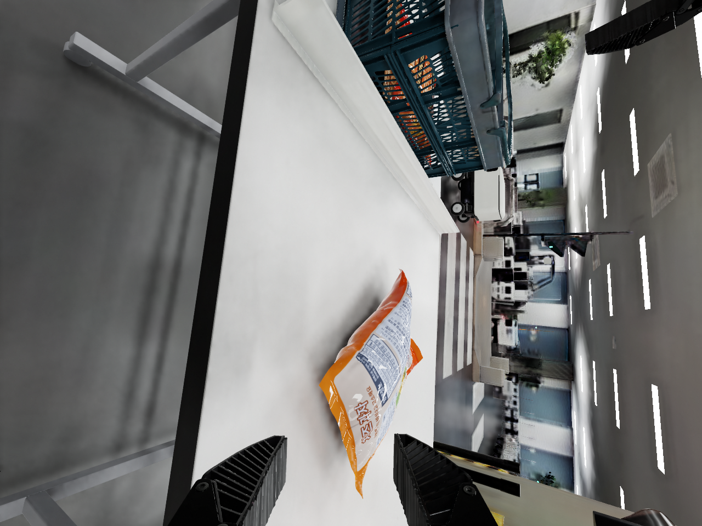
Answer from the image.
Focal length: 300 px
If I'm looking through this camera, how far away is the orange snack bag at (370, 397)? 0.281 meters
Depth of the dark teal basket at (478, 66) from the viewer? 0.301 meters
Can you tell me whether the spot at pixel (359, 34) or the white divider at (305, 34) is closer to the camera? the white divider at (305, 34)
distance the dark teal basket at (478, 66) and the orange snack bag at (370, 397) 0.345 meters
what is distance between the spot at pixel (22, 245) and the white divider at (305, 34) 0.783 meters
